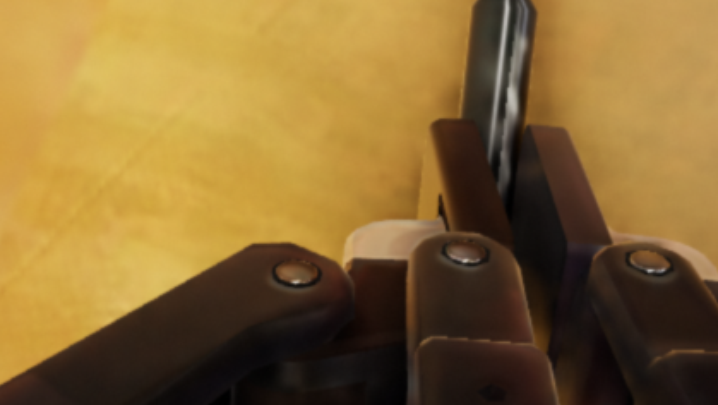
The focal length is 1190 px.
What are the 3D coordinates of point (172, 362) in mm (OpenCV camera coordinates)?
(-17, 14, 105)

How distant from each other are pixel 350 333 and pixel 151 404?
0.03 metres

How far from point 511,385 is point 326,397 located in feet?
0.09

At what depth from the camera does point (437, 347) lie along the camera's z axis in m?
0.10

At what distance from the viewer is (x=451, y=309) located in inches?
4.58

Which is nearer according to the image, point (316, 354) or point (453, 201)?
point (316, 354)

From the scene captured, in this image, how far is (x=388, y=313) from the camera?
0.410 ft

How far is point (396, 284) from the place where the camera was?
0.13m

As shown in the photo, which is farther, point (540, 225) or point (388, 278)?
point (540, 225)

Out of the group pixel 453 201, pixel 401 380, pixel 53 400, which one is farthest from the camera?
pixel 453 201

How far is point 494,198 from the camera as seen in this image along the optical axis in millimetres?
145

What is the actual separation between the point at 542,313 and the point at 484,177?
0.02m

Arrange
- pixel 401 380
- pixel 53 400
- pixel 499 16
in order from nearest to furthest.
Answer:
1. pixel 53 400
2. pixel 401 380
3. pixel 499 16

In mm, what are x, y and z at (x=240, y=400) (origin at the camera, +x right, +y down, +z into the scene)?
(-12, 20, 123)

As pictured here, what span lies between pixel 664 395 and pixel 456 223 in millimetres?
40

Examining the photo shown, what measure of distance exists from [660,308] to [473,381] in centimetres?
3.0

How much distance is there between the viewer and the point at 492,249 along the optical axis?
127mm

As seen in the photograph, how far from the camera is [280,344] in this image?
11.3cm

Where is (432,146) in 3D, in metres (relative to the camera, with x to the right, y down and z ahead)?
(0.010, -0.008, 0.161)

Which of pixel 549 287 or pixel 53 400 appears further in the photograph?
pixel 549 287

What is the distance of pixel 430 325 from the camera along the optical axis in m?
0.11

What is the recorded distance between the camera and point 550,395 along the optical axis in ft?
0.32
